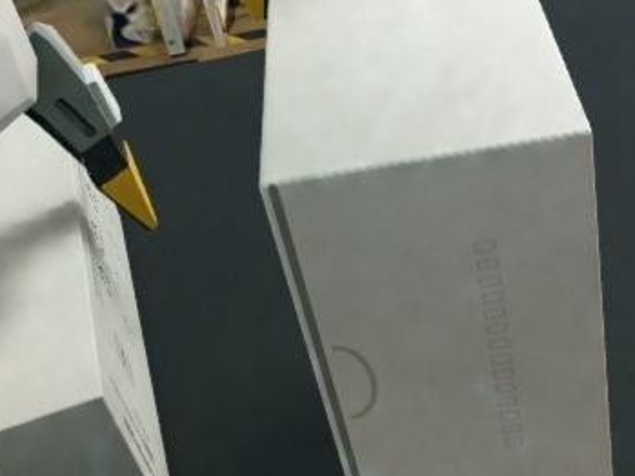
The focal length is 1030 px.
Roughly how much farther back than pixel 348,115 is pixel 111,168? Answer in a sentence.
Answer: In this image, pixel 111,168 is behind pixel 348,115 by roughly 31.2 cm.
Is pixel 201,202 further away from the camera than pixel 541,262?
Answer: Yes.
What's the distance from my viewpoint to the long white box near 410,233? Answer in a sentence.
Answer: The z-distance from the camera to the long white box near 410,233 is 19.9 cm.
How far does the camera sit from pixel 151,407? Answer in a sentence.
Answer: As far as I can tell, pixel 151,407 is 55.6 cm from the camera.
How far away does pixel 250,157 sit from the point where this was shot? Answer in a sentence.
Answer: The range from the camera to pixel 250,157 is 73.8 cm.
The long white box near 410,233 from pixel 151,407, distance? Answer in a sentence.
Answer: The real-world distance between the long white box near 410,233 and pixel 151,407 is approximately 38.3 cm.
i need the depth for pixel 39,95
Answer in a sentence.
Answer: In camera coordinates, pixel 39,95 has a depth of 48.1 cm.
